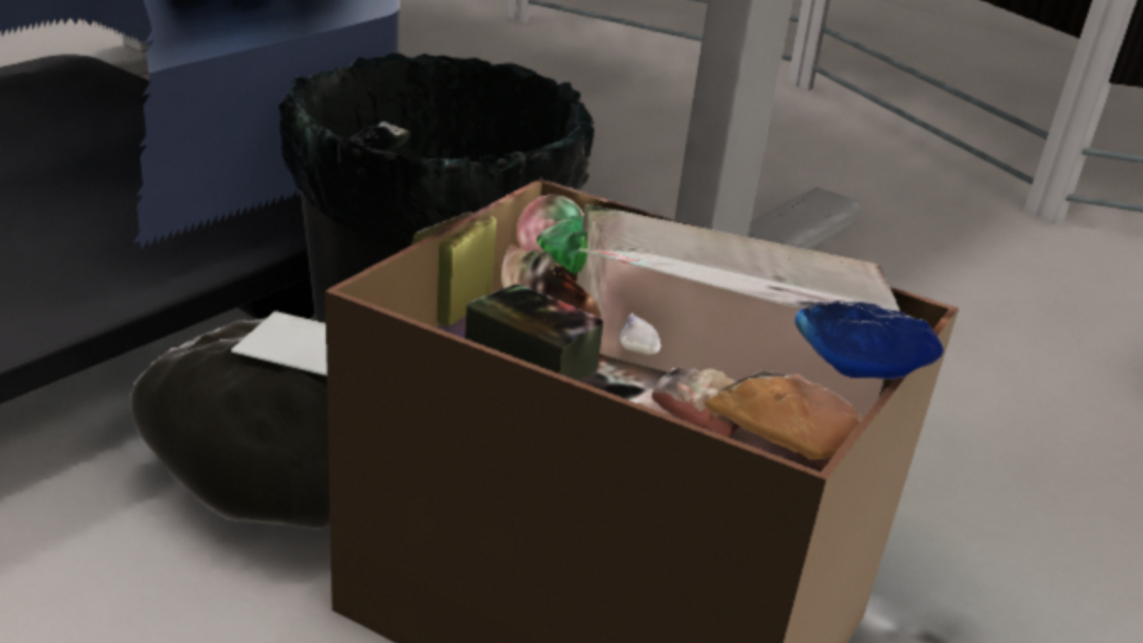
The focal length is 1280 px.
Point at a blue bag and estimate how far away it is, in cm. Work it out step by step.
Pixel: (885, 350)
Opposite edges: (803, 336), (941, 344)
Size in pixels = √((941 - 803)² + (344 - 336)²) = 138 px
True size ≈ 7.9 cm
Depth = focal length · true size / size in pixels = 1280 · 7.9 / 138 = 73.3 cm
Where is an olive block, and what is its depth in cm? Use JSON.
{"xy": [465, 259], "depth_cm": 90.0}
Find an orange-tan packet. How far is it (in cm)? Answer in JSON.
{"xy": [769, 394], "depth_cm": 74.8}
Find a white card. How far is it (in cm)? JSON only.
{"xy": [282, 335], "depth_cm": 99.3}
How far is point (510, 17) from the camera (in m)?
2.224
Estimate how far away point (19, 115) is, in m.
1.418
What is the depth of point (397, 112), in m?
1.156
